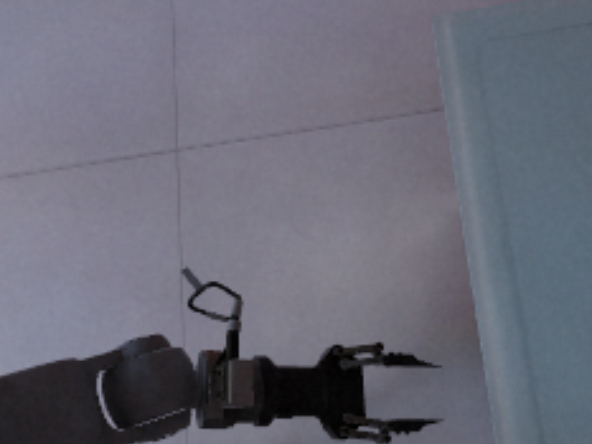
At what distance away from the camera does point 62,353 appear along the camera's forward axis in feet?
3.877

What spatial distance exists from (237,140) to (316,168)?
13.9cm

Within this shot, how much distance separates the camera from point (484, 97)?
0.715 metres

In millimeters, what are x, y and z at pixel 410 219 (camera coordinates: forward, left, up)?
(1150, -162, 6)

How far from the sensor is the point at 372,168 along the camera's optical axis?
118.2 centimetres

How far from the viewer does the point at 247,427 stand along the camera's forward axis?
1.105 m

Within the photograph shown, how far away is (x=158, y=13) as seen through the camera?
133.0 cm

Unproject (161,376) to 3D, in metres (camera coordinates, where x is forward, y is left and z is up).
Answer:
(0.720, 0.127, -0.144)

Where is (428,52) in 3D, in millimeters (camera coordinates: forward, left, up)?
(1220, -202, 267)

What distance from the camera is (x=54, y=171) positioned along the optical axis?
127.6 centimetres

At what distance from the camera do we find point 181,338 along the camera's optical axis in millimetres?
1157

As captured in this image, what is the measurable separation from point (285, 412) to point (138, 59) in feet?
2.500

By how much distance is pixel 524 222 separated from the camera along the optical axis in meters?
0.678

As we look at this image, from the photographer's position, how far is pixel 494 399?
643mm
